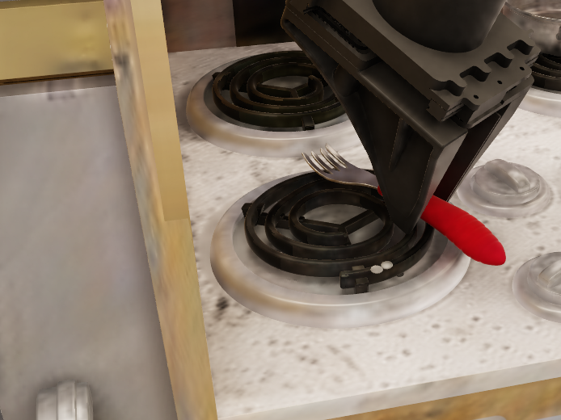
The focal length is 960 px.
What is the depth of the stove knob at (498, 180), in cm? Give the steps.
Physical size ≈ 3.8 cm
Opposite edges: (474, 174), (539, 191)
Apparent size = √((539 - 474)² + (191 - 174)²) = 67 px
Depth = focal length · physical size / apparent size = 960 · 3.8 / 67 = 54.4 cm
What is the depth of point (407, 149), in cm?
45.6
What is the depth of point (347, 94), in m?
0.45
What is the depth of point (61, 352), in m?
0.37
